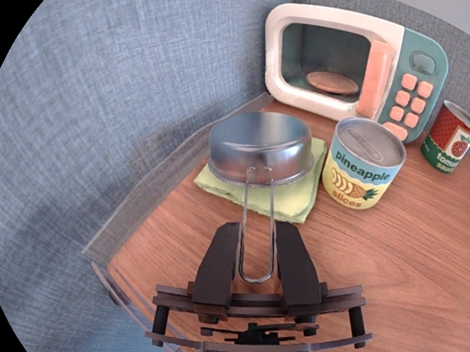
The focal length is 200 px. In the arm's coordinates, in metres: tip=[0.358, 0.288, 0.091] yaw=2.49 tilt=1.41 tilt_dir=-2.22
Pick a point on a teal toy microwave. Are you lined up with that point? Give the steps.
Teal toy microwave: at (337, 63)
Going straight down, the gripper lands at: (259, 254)
Gap right in the image ≈ 0.097 m
Gap up in the image ≈ 0.192 m
Image right, in the arm's axes = (cos(yaw), sin(yaw)) = (cos(2.49), sin(2.49)) = (-0.795, 0.606)
Image up, in the arm's axes = (-sin(yaw), cos(yaw)) = (-0.606, -0.795)
Move = gap right · image right + gap up · image up = 0.097 · (-0.795, 0.606) + 0.192 · (-0.606, -0.795) = (-0.193, -0.094) m
Target = tip + move = (0.358, 0.288) + (-0.193, -0.094) = (0.165, 0.194) m
Length of the move = √((-0.193)² + (-0.094)²) = 0.215 m
Lined up (within 0.02 m)? 0.215 ≥ 0.02, so no
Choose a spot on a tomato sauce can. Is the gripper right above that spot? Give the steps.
Tomato sauce can: at (447, 125)
Going straight down, the gripper lands at: (259, 254)
Gap right in the image ≈ 0.232 m
Gap up in the image ≈ 0.106 m
Image right, in the arm's axes = (cos(yaw), sin(yaw)) = (cos(2.49), sin(2.49)) = (-0.795, 0.606)
Image up, in the arm's axes = (-sin(yaw), cos(yaw)) = (-0.606, -0.795)
Move = gap right · image right + gap up · image up = 0.232 · (-0.795, 0.606) + 0.106 · (-0.606, -0.795) = (-0.249, 0.056) m
Target = tip + move = (0.358, 0.288) + (-0.249, 0.056) = (0.109, 0.344) m
Length of the move = √((-0.249)² + 0.056²) = 0.255 m
Lined up (within 0.02 m)? 0.255 ≥ 0.02, so no
